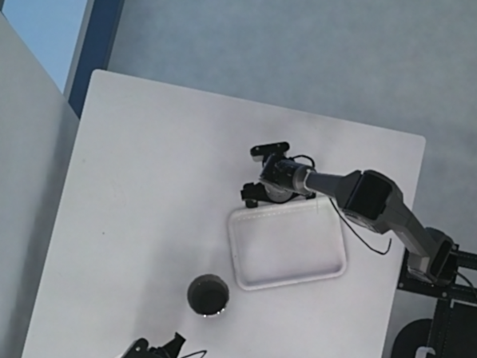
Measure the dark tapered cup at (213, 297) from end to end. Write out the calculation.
Real size ≈ 8.8 cm
Opposite edges: (187, 288), (228, 302)
Size in the image = sqrt((228 - 187)^2 + (302 - 288)^2) = 43 px
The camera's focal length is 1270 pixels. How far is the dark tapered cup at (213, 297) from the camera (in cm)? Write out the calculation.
Distance from the camera = focal length * real size / size in the image = 1270 * 8.8 / 43 = 259.9 cm
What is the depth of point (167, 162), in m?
2.765
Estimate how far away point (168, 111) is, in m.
2.781
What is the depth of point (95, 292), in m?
2.726
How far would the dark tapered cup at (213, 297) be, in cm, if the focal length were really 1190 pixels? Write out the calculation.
Distance from the camera = focal length * real size / size in the image = 1190 * 8.8 / 43 = 243.5 cm
